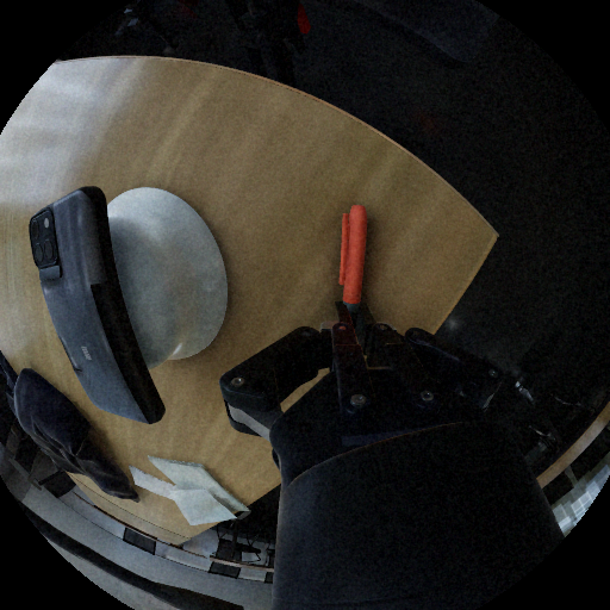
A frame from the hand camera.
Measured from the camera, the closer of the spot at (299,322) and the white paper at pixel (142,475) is the spot at (299,322).
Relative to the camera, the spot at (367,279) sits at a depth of 6.5 inches.
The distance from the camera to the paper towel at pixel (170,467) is 11.1 inches.
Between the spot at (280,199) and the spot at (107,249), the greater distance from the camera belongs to the spot at (280,199).
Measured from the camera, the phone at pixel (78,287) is 3.3 inches away.
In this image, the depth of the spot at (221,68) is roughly 4.0 inches.
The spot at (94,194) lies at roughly 2.8 inches from the camera.
